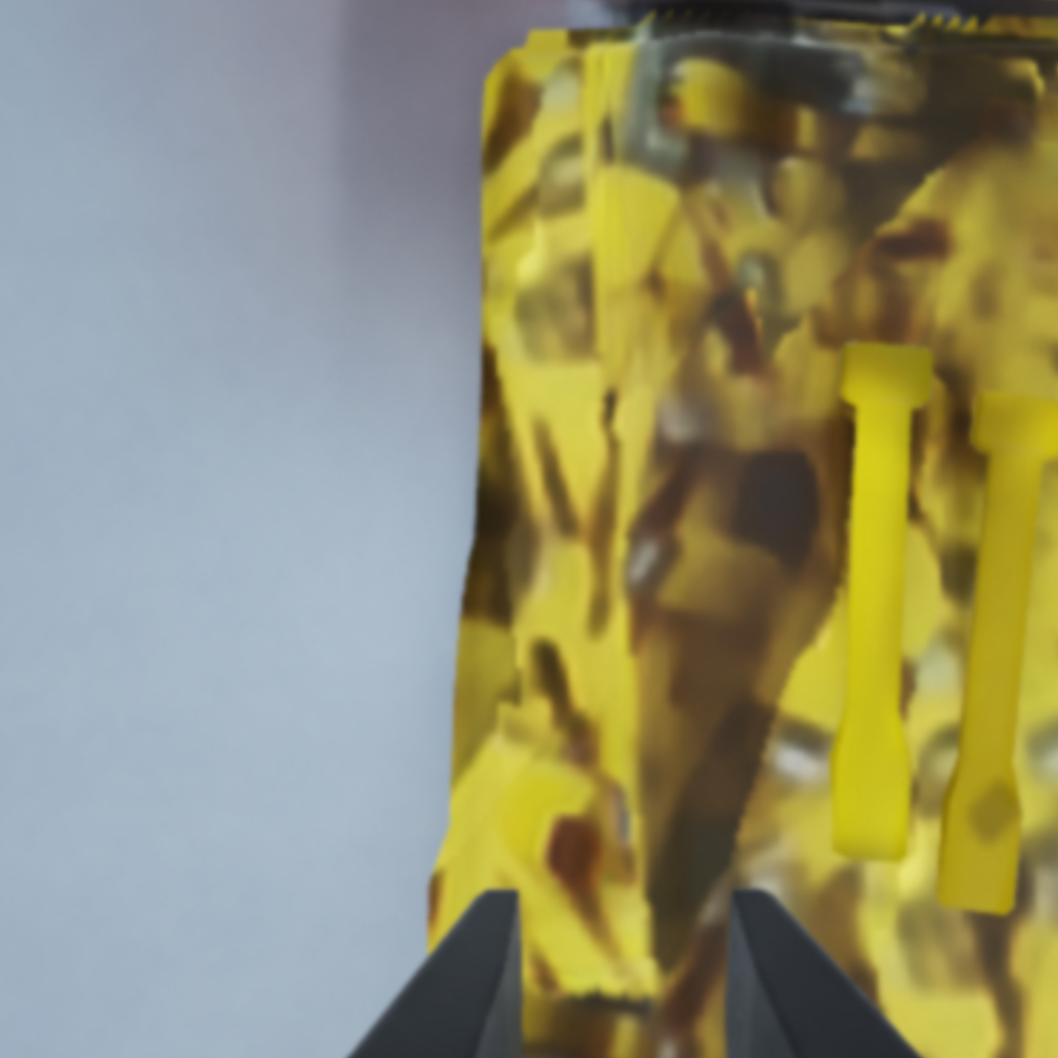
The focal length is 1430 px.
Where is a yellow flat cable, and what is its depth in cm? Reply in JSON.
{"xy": [871, 788], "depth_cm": 16.0}
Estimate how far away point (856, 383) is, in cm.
16.7
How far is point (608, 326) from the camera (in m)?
0.178
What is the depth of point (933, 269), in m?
0.180
